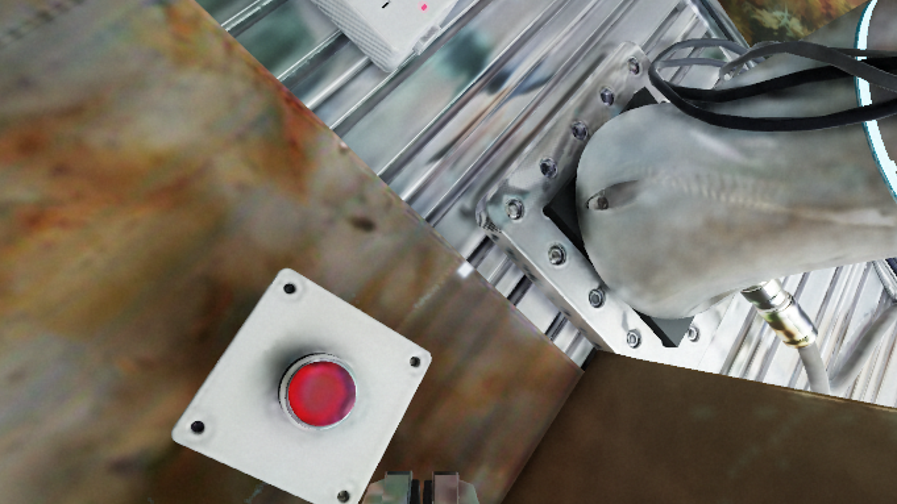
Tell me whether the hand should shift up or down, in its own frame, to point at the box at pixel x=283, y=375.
down

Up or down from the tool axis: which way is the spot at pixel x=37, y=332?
down

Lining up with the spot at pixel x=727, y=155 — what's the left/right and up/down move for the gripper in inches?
right by 6.0; up by 2.0

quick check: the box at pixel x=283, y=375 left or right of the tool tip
left

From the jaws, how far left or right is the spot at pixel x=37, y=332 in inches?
left by 7.4

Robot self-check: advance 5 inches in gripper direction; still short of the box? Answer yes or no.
No

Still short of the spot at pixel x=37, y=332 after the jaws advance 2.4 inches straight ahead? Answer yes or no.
Yes

